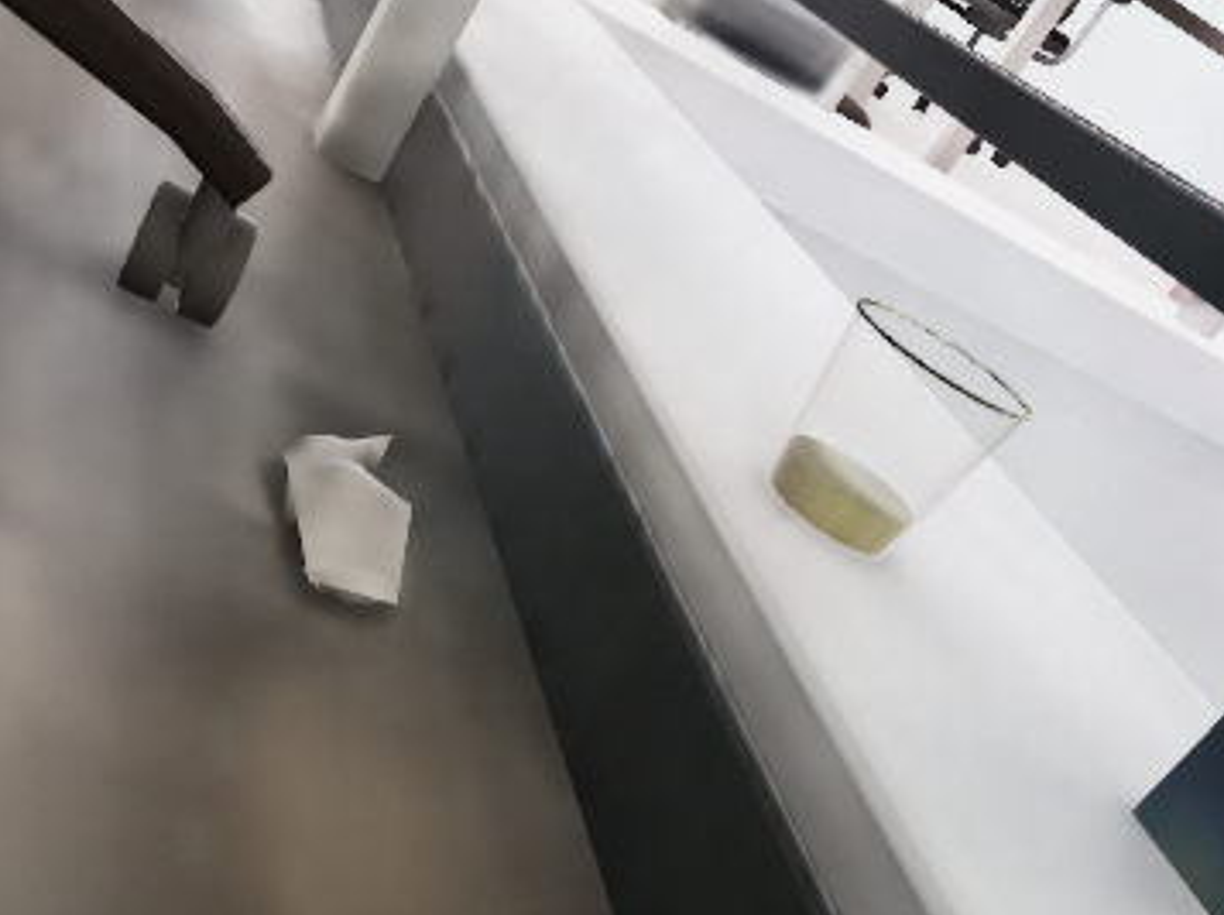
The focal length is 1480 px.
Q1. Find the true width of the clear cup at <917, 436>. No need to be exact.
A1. Around 6 centimetres

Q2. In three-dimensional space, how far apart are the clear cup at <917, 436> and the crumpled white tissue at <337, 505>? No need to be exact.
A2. Around 21 centimetres

